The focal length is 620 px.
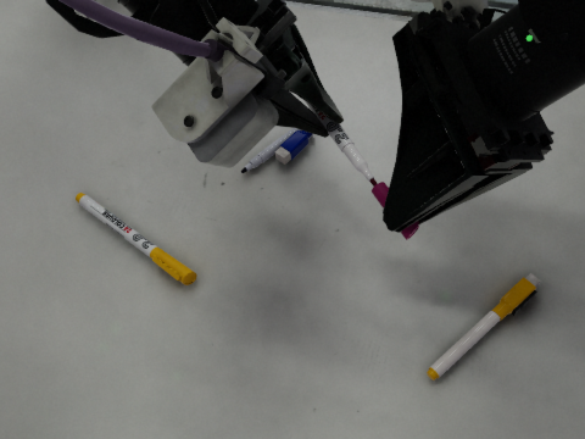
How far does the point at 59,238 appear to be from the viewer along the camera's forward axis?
1.729 ft

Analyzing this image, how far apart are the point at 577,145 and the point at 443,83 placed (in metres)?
0.224

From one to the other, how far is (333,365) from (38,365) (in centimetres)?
22.3

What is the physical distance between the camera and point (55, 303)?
49.4 centimetres

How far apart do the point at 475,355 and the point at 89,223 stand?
13.02 inches

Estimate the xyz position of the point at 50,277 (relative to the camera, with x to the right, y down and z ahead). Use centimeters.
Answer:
(-19.9, 4.8, 50.7)

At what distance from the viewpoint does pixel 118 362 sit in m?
0.462

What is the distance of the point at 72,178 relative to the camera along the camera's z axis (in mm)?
560

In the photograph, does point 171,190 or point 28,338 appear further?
point 171,190

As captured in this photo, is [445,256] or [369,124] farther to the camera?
[369,124]

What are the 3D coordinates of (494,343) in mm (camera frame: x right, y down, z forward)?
(143, 88, 444)

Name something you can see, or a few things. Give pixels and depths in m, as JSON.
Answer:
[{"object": "yellow pen cap", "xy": [518, 300], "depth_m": 0.446}, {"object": "blue pen cap", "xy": [293, 151], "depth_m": 0.537}]

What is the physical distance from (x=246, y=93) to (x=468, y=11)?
0.171m

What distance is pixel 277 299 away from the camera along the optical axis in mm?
478

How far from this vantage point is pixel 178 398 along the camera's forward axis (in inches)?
17.48

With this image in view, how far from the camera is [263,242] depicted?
0.506 metres

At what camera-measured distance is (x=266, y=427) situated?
0.428 metres

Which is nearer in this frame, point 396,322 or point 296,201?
point 396,322
